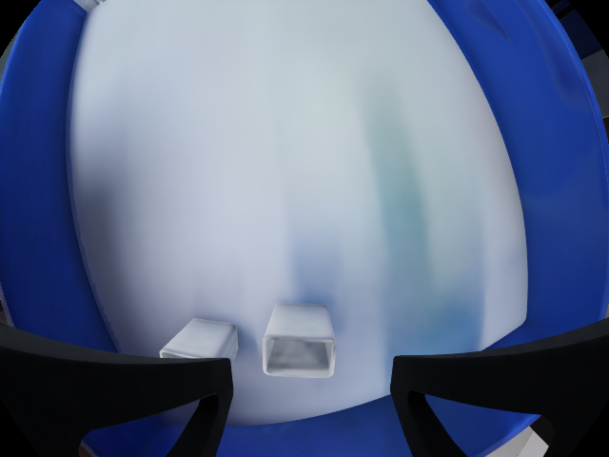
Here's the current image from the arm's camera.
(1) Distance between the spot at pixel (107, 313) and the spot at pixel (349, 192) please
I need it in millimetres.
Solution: 218 millimeters
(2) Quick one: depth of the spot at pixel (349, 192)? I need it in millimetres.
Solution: 141 millimeters
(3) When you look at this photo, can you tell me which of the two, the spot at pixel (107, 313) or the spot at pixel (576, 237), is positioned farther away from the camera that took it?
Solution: The spot at pixel (107, 313)
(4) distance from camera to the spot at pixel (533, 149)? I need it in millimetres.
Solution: 112 millimeters
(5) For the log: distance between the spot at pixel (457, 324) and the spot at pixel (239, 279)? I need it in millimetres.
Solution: 162 millimeters
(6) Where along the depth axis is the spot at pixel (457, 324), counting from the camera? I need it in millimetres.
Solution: 147 millimeters
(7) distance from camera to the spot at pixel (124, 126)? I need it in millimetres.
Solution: 137 millimeters
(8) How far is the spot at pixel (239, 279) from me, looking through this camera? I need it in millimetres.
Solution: 145 millimeters
